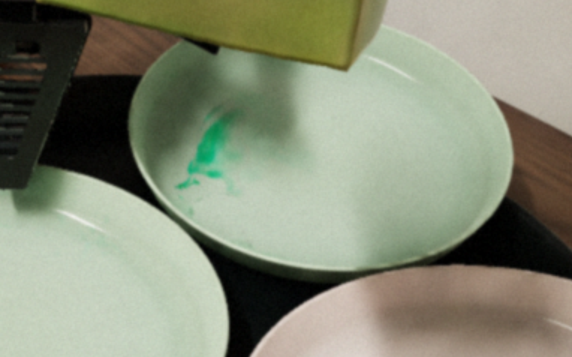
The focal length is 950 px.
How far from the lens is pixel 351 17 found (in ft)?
0.594

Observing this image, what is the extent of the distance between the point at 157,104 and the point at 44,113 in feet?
0.340

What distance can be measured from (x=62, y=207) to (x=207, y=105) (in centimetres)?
10.9

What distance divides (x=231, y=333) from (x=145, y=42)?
26.8cm

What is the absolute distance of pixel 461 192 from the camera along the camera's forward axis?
0.470m

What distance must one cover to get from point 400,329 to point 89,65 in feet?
0.867

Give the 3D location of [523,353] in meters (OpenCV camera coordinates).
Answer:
(0.094, 0.069, 0.386)

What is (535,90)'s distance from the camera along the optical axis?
1.973 ft

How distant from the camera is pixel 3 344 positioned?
0.350 m

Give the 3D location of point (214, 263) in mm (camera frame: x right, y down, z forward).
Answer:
(-32, 37, 421)

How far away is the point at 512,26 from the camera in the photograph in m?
0.599

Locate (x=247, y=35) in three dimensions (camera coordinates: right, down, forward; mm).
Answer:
(-8, -28, 186)

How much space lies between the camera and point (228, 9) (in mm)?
184

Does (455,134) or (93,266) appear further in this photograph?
(455,134)

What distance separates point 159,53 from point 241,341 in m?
0.259

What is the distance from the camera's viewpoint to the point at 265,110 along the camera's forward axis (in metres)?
0.498

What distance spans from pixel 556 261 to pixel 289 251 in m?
0.120

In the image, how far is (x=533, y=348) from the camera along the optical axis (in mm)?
389

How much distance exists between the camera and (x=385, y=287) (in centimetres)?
40.0
